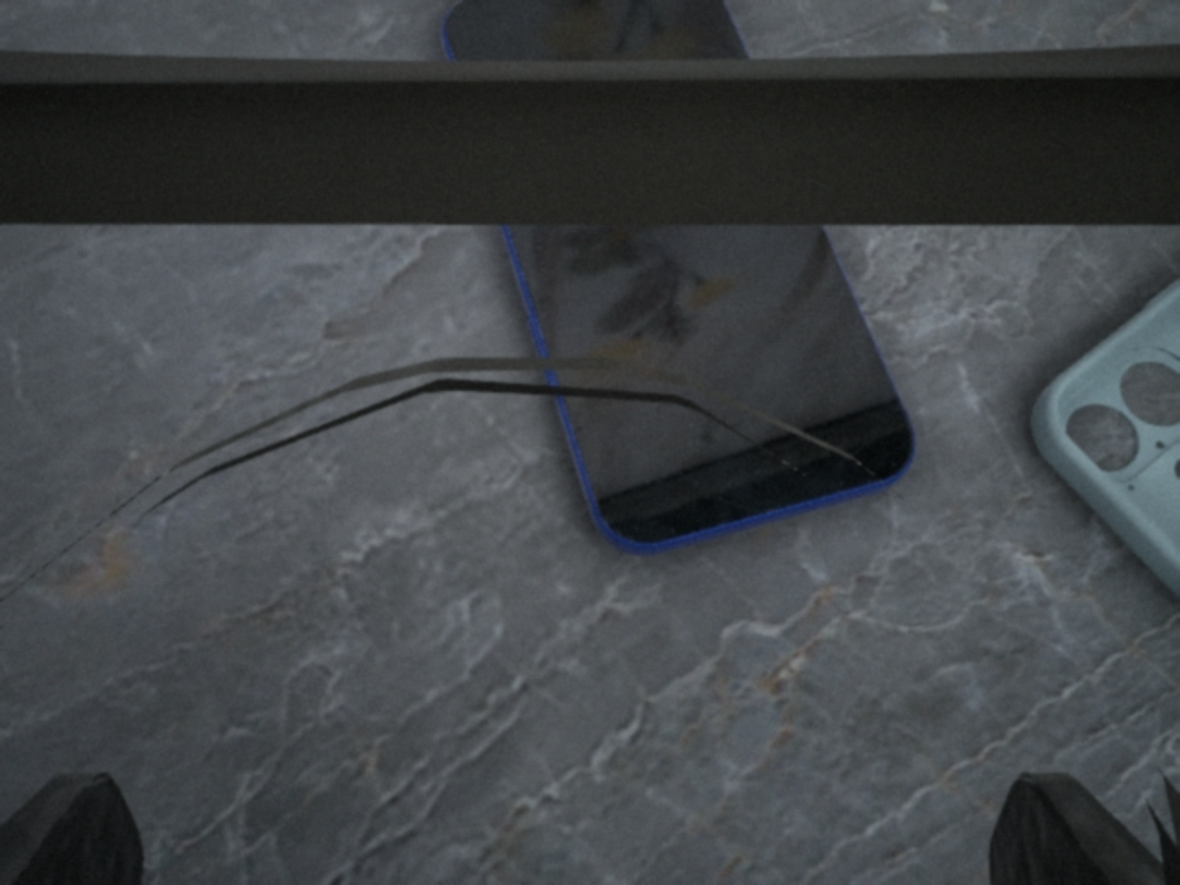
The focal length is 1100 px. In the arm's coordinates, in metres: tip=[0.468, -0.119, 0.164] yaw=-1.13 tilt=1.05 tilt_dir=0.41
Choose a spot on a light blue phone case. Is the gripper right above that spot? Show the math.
Light blue phone case: at (1144, 504)
Where the gripper would land: (556, 836)
Error right in the image ≈ 0.125 m
Error up in the image ≈ 0.067 m
Image right, in the arm's axes = (cos(yaw), sin(yaw)) = (cos(-1.13), sin(-1.13)) = (0.427, -0.904)
Image up, in the arm's axes = (-sin(yaw), cos(yaw)) = (0.904, 0.427)
Move = error right × image right + error up × image up = 0.125 × (0.427, -0.904) + 0.067 × (0.904, 0.427) = (0.114, -0.084) m
Target = tip + move = (0.468, -0.119) + (0.114, -0.084) = (0.582, -0.203) m
Length of the move = √(0.114² + (-0.084)²) = 0.142 m
Lined up (within 0.02 m)? 0.142 ≥ 0.02, so no
